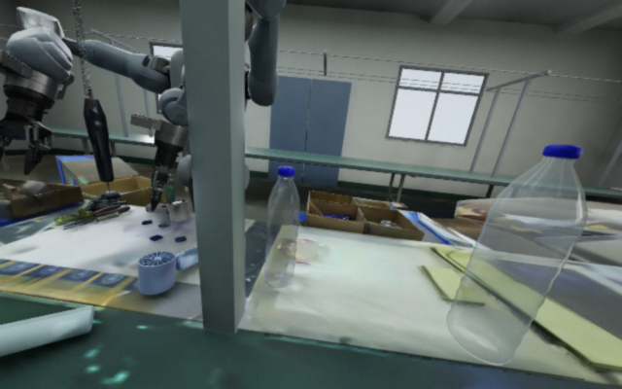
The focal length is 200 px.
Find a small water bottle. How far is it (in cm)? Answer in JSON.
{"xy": [281, 196], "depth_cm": 33.8}
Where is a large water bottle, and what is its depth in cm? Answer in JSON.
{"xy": [501, 308], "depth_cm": 26.6}
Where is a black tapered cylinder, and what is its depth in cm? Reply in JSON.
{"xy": [106, 173], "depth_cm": 49.0}
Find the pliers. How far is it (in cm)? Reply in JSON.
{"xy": [126, 208], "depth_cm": 63.4}
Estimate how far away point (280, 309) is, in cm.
34.6
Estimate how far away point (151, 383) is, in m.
0.235
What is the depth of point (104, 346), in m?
0.268
